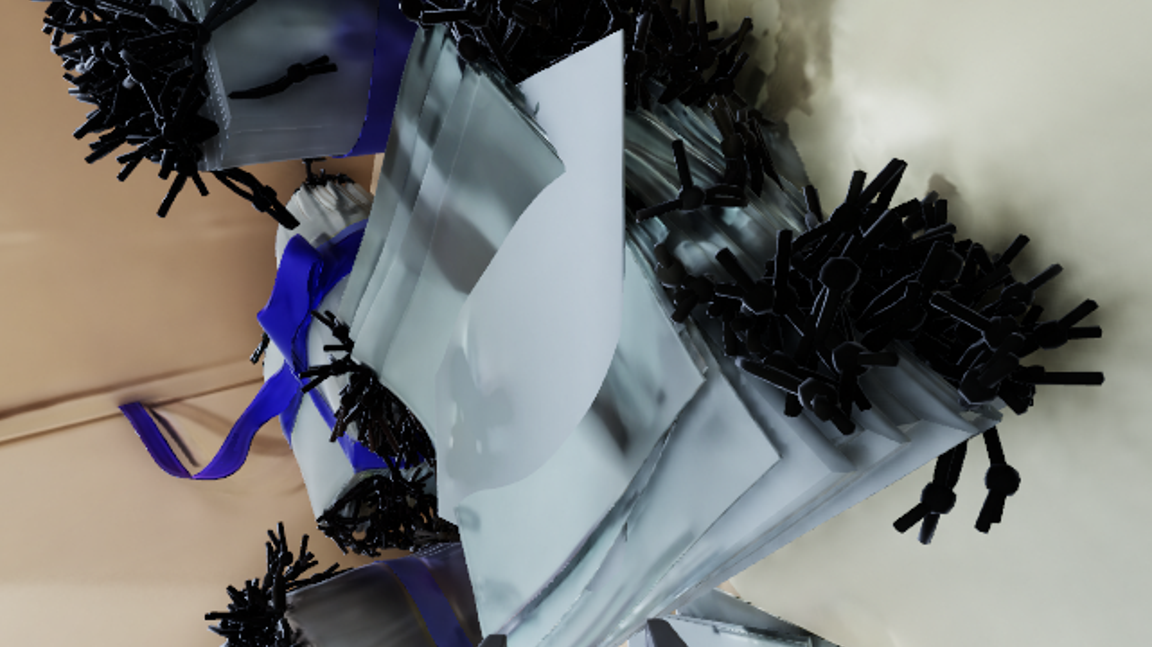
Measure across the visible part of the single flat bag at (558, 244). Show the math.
Actual size ≈ 18.3 cm
Edge pixels: (490, 488), (618, 30)
Size in the image = √((618 - 490)² + (488 - 30)²) = 476 px
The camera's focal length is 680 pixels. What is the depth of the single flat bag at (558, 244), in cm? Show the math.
Depth = focal length · actual size / size in the image = 680 · 18.3 / 476 = 26.1 cm
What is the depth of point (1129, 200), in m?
0.208
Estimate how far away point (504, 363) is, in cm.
27.5
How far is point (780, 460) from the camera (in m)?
0.182
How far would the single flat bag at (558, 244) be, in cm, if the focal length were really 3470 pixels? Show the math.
Depth = focal length · actual size / size in the image = 3470 · 18.3 / 476 = 133.4 cm
